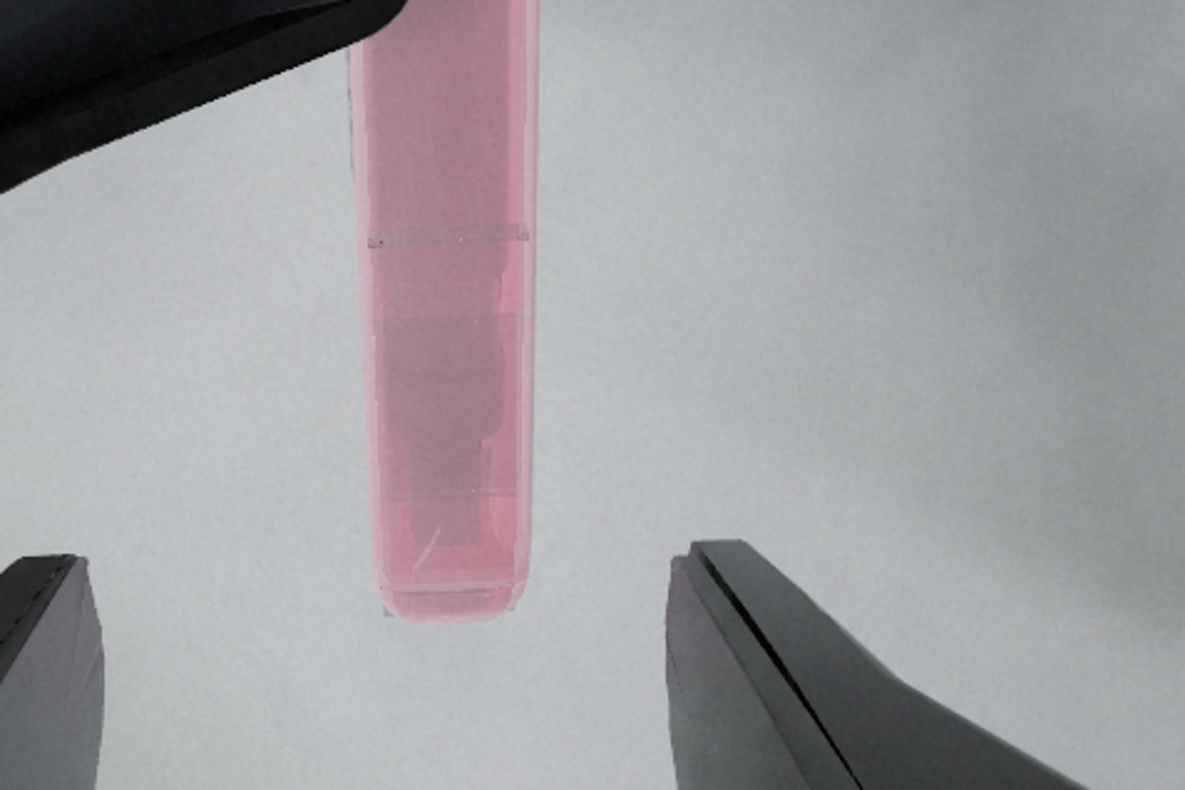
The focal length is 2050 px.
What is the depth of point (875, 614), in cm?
31.6
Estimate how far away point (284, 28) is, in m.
0.14
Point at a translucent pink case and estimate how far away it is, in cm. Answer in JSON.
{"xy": [428, 423], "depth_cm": 16.4}
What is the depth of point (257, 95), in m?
0.38
